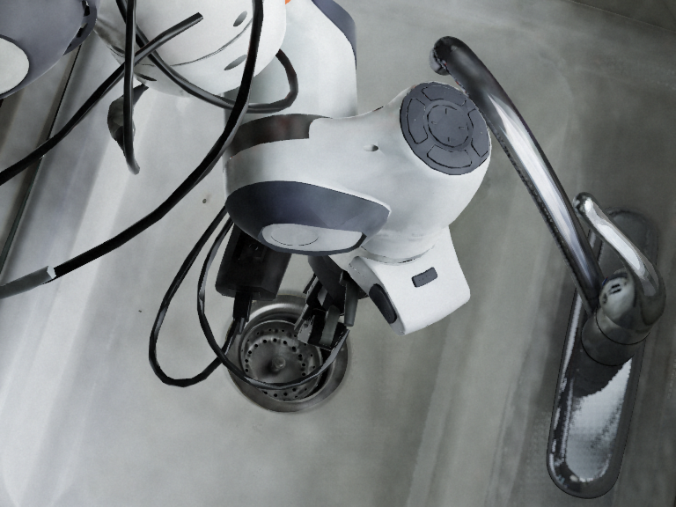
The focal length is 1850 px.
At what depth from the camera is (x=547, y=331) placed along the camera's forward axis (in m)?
1.49

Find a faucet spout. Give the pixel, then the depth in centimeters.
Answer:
(481,81), 139.7 centimeters

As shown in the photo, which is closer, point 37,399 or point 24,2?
point 24,2

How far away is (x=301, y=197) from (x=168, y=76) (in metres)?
0.28

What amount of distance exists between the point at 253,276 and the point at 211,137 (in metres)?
0.41

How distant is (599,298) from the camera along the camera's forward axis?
1407 mm

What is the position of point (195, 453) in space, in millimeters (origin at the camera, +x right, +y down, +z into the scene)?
(-123, 174, 1604)

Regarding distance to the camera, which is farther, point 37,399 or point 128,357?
point 128,357

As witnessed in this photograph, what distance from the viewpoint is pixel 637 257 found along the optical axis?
4.431ft

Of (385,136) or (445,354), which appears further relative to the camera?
(445,354)

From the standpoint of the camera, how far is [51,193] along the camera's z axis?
4.786 feet

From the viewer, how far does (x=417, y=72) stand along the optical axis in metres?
1.66

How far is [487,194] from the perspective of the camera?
173.4cm

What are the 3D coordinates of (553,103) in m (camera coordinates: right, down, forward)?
(0.188, -0.131, 1.619)

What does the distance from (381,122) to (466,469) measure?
41.0 centimetres

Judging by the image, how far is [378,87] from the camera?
1.69 meters

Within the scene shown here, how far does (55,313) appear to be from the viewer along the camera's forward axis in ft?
4.79

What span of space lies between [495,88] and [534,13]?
0.22m
